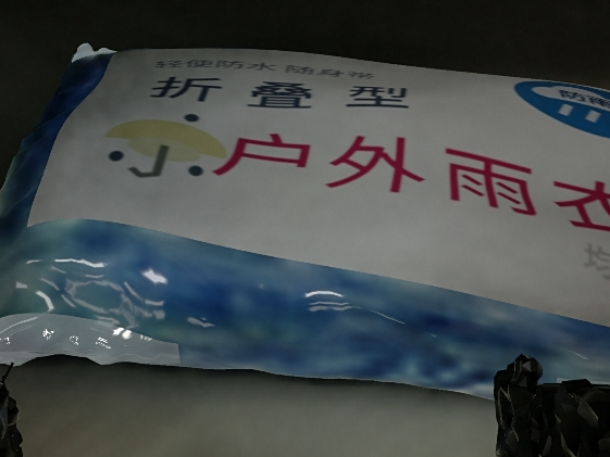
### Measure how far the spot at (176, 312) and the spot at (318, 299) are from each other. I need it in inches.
Best guess: 0.8 inches.

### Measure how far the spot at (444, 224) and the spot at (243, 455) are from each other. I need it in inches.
Best guess: 1.7 inches.

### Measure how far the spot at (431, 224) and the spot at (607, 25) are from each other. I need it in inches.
Best guess: 5.1 inches.

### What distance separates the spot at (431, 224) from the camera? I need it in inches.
The camera is 7.2 inches from the spot at (431, 224).

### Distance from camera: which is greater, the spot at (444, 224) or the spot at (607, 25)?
I'd go with the spot at (607, 25).

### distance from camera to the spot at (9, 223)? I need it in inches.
The depth is 7.4 inches.

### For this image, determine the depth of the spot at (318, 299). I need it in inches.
Approximately 6.9 inches.

